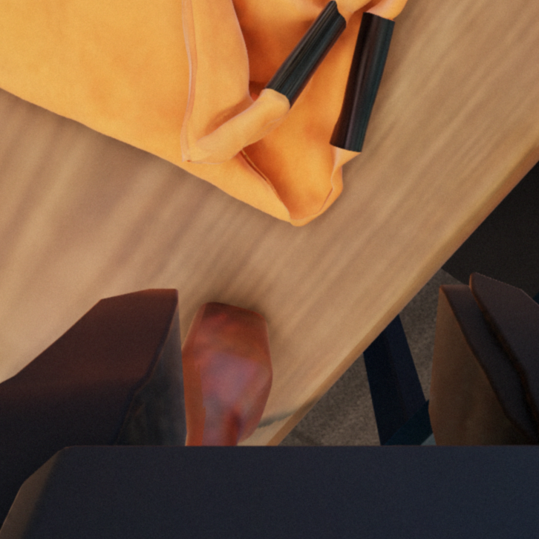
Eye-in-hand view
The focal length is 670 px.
how much sideways and how much vertical for the gripper to target the surface at column 252, row 7
[cm]
left 1.3; up 3.5
need the TCP aimed at the surface at column 397, row 44, camera frame up or down?
up
Sideways adjustment for the surface at column 397, row 44? [cm]
right 3.9
